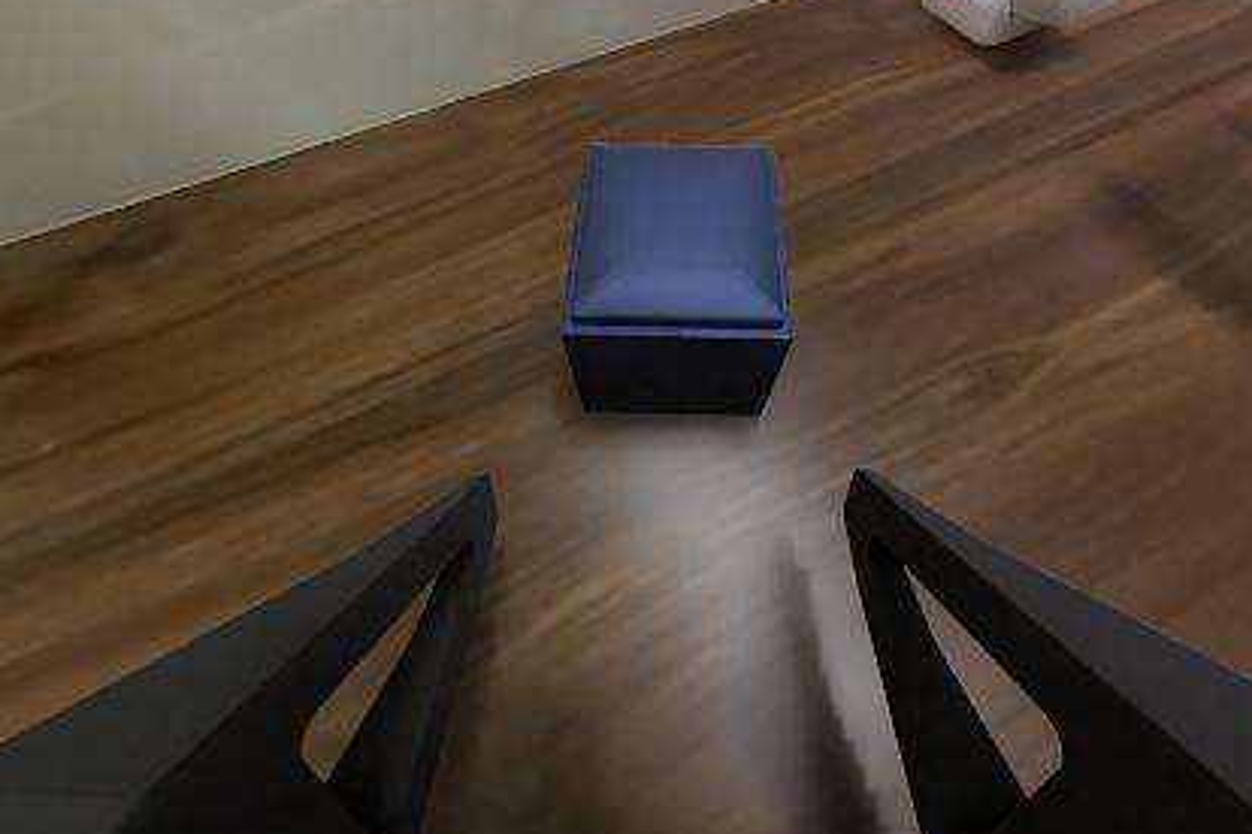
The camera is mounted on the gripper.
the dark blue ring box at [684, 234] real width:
5.7 centimetres
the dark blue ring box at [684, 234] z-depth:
12.9 centimetres
